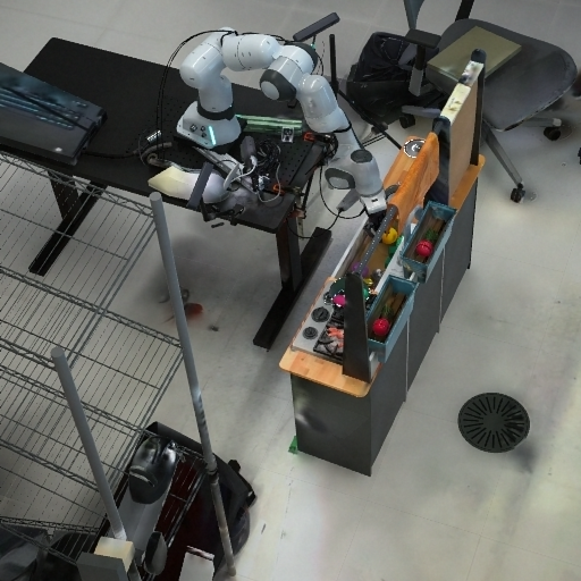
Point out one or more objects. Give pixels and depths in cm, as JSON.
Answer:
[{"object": "red toy", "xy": [382, 325], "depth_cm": 377.1}, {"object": "orange towel", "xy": [418, 190], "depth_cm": 376.2}]

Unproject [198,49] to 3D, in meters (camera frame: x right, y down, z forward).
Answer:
(-0.298, -0.776, 3.974)

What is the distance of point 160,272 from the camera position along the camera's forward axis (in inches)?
193.70

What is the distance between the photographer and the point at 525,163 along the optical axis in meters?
5.175

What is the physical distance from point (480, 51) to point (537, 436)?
1.358 metres

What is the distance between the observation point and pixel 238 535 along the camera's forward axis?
417.3 cm

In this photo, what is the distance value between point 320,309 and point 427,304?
0.498 meters

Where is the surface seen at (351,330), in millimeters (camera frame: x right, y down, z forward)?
(180, 119, 3656)

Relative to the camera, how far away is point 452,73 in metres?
4.759

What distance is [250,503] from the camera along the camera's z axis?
423.1 cm

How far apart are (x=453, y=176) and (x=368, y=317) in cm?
69.5

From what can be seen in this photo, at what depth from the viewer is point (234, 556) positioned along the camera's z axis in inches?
162.35

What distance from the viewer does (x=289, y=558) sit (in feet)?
13.472

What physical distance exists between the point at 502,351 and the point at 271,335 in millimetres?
861

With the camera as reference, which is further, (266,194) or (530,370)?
(530,370)

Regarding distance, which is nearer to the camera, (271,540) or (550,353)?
(271,540)

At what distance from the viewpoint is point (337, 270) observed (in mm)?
4143

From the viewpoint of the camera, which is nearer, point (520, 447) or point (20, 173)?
point (520, 447)
